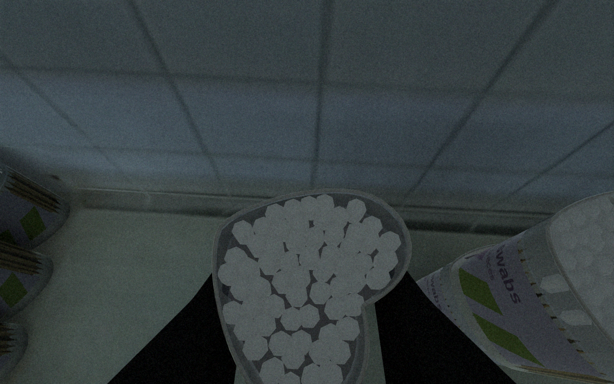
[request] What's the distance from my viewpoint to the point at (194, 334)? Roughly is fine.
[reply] 8 cm
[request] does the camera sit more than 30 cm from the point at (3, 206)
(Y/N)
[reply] N
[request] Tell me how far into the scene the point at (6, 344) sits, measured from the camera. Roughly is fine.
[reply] 20 cm
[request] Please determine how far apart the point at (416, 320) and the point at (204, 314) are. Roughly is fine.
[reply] 6 cm
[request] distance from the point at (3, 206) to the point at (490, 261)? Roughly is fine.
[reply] 29 cm
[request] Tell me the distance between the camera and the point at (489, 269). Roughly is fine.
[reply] 13 cm
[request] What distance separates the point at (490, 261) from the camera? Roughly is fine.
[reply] 13 cm
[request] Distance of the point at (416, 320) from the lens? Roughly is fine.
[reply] 8 cm
